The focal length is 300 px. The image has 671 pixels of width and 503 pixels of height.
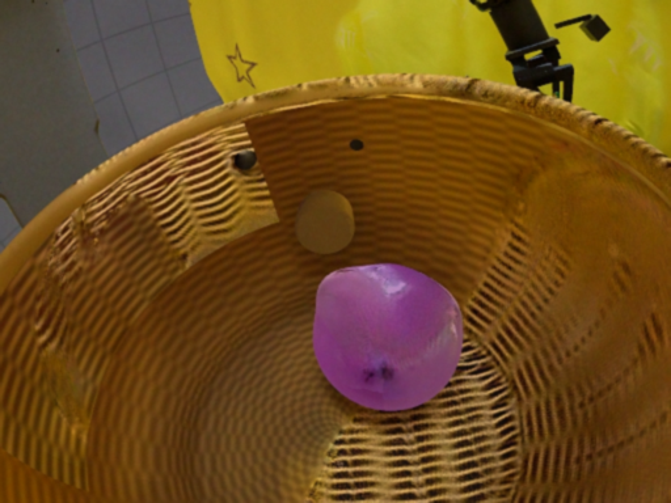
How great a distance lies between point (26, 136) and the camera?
0.221 metres

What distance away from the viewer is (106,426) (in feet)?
0.326

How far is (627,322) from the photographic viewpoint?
0.243 feet

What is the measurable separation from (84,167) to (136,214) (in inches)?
12.31

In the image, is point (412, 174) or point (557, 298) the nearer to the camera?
point (557, 298)

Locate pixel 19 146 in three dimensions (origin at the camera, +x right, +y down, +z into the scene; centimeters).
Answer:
(-39.8, -13.3, 21.5)

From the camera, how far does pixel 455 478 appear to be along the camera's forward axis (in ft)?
0.345

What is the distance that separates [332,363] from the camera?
0.399 ft

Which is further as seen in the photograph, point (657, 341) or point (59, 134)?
point (59, 134)

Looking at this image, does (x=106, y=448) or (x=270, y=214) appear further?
(x=270, y=214)

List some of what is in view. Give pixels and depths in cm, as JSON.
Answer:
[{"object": "purple onion", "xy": [401, 313], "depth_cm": 11.6}]

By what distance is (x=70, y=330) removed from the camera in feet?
0.328

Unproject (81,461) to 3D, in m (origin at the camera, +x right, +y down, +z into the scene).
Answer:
(-0.111, 0.092, 0.077)

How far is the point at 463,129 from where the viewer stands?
0.118m

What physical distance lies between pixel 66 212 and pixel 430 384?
0.156 m

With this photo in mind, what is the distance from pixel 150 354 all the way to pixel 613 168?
220mm

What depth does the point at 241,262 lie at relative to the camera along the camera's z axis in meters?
0.184

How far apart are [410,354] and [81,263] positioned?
14.9 centimetres
